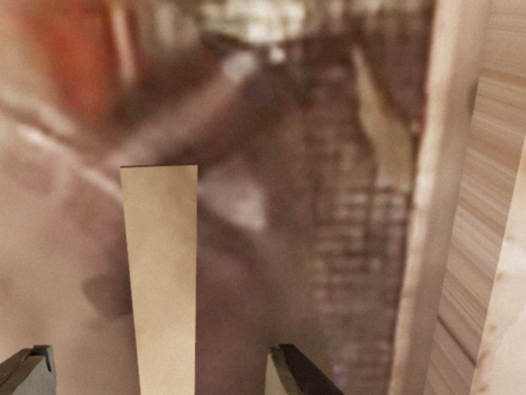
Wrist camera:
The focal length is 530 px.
1. To have my jaws aim straight at the spot at (x=499, y=41), which way in my camera view: up or down?
Up.
2. Give the lateral move that would center the gripper on the spot at (x=482, y=113).
5.0 cm right.
3. Can you tell me the distance from the gripper's fingers to the spot at (x=491, y=82)?
7.1 cm.
4. How far must the arm move sideways so the gripper is aligned with the spot at (x=499, y=41)?
5.0 cm right.
5. Tell me how much farther the gripper must advance to line up with the spot at (x=499, y=41).
0.6 cm.
6. From this vantage point, how far off is the spot at (x=482, y=113)?
7.9 cm.
